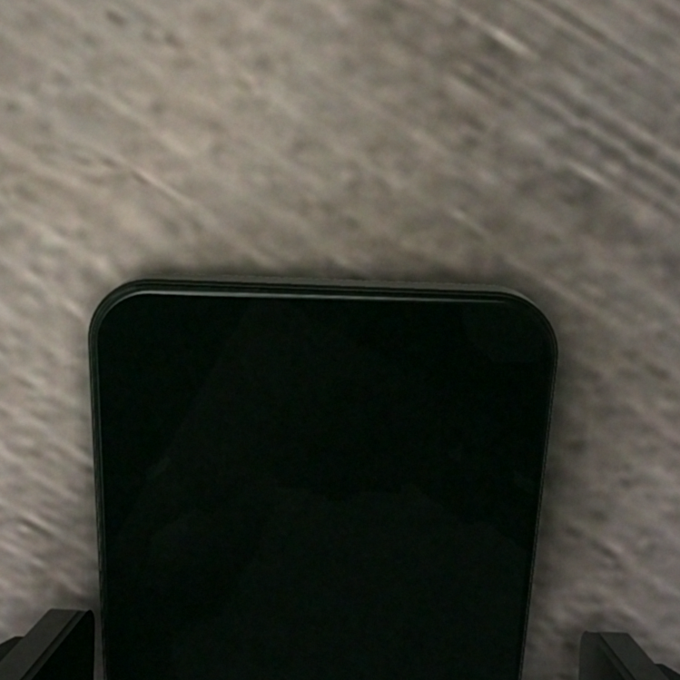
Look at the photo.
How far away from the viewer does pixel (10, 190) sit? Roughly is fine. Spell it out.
thirteen centimetres
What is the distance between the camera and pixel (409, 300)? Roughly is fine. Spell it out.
twelve centimetres
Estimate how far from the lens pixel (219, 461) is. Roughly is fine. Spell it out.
thirteen centimetres
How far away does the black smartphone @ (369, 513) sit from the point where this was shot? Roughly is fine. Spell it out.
thirteen centimetres
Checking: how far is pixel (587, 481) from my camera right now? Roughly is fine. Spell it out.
fourteen centimetres
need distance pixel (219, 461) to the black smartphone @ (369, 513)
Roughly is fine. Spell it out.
three centimetres
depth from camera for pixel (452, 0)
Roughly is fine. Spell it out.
twelve centimetres
